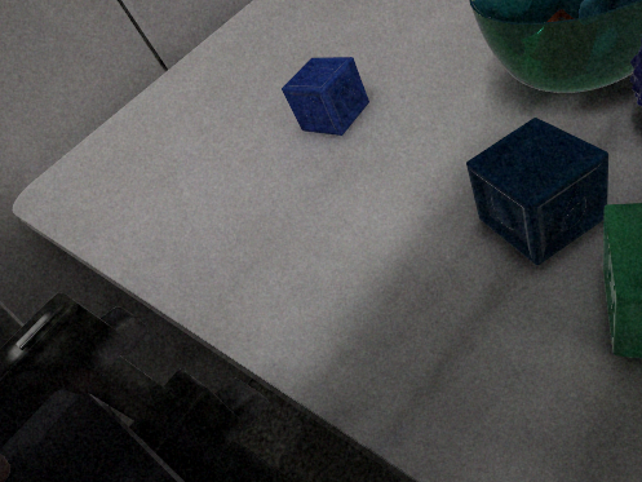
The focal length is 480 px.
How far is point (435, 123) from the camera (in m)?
0.420
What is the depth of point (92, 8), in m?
0.678
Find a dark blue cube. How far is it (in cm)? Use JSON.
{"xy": [535, 191], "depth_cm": 25.8}
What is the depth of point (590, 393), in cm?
22.9
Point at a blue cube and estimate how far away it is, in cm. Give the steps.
Position in the image: (333, 96)
Edges: (293, 113), (361, 79)
Apparent span = sqrt((361 - 293)^2 + (113 - 79)^2) = 76 px
True span: about 7.5 cm
Distance = focal length * true span / apparent span = 480 * 7.5 / 76 = 47.4 cm
